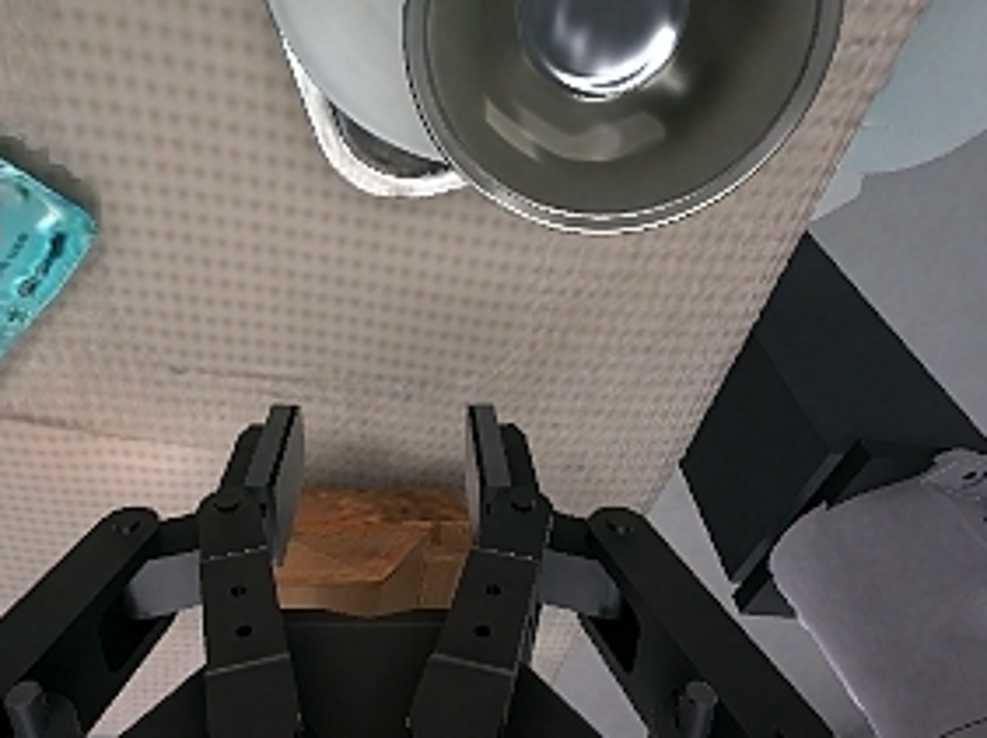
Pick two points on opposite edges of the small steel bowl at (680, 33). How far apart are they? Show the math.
Real size ≈ 13.6 cm
Edge pixels: (402, 15), (842, 15)
Size in pixels = 842 - 402 = 440 px
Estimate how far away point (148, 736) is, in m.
0.110
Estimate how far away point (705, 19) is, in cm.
28.7
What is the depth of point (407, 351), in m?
0.411
